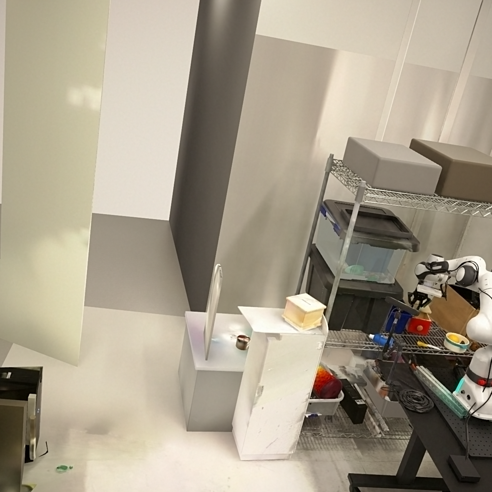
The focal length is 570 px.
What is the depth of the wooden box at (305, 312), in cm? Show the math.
True span ≈ 21.2 cm
Endpoints: (287, 300), (320, 323)
Apparent span = sqrt((320 - 287)^2 + (323 - 300)^2) = 40 px
Distance = focal length * true span / apparent span = 570 * 21.2 / 40 = 302.1 cm
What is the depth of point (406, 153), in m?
2.861
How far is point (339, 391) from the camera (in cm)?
332.1
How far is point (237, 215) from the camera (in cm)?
368.7
